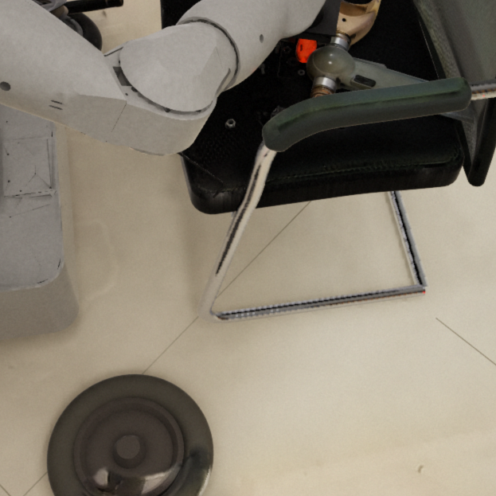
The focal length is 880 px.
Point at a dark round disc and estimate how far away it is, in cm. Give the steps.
Position in the image: (111, 473)
Edge pixels: (47, 452), (213, 452)
Apparent size = 213 − 47 = 166 px
True size ≈ 28.8 cm
Depth = focal length × true size / apparent size = 880 × 28.8 / 166 = 152.7 cm
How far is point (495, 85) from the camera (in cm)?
120.0
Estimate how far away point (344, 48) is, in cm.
143.4
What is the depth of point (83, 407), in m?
1.567
